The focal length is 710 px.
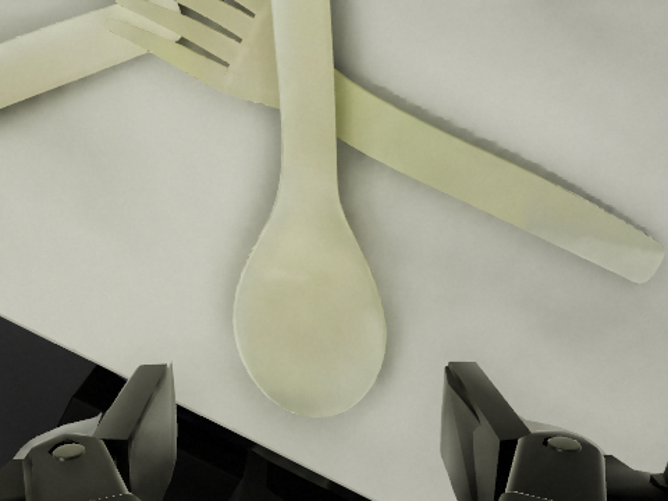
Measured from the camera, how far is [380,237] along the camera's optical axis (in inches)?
7.19

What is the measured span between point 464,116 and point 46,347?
933 millimetres

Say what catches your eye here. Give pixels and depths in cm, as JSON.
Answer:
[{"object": "plastic spoon", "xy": [313, 279], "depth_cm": 18.3}, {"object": "plastic fork", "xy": [626, 245], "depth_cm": 18.2}]

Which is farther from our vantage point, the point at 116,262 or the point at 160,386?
the point at 116,262

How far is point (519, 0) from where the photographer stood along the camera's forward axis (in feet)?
0.564

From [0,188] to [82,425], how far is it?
0.284ft

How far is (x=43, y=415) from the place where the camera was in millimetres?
1006

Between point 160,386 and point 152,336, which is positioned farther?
point 152,336

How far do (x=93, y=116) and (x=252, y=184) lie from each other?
0.139 feet

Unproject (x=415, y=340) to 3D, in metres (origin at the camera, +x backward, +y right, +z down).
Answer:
(-0.189, 0.021, 0.024)

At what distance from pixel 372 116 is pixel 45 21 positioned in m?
0.082

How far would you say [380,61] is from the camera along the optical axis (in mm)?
174

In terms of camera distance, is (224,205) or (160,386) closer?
(160,386)

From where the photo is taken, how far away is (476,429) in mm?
123

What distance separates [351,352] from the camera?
18.3cm

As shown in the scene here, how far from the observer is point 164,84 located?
0.566ft

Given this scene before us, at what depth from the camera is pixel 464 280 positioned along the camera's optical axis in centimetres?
18.6

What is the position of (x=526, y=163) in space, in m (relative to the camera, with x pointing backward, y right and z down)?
(-0.180, 0.048, -0.022)
